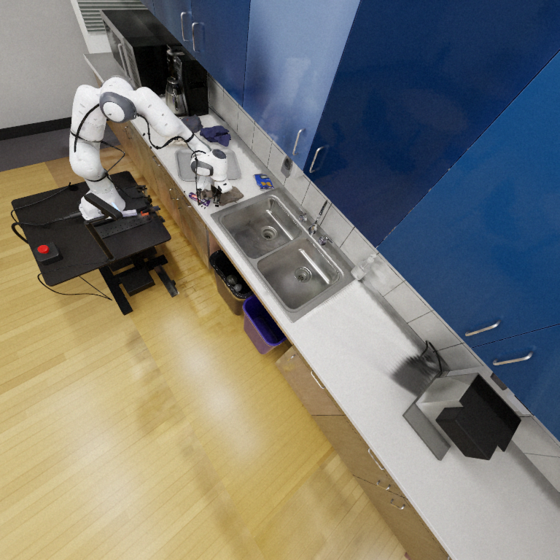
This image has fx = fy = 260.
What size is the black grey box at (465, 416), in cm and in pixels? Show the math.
True size ≈ 40.1 cm
Edge pixels: (430, 450), (494, 390)
Size in pixels = sqrt((494 - 430)^2 + (450 - 390)^2) = 88 px
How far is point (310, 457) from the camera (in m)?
1.827
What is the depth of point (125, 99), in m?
0.966
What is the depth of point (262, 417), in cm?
188.2
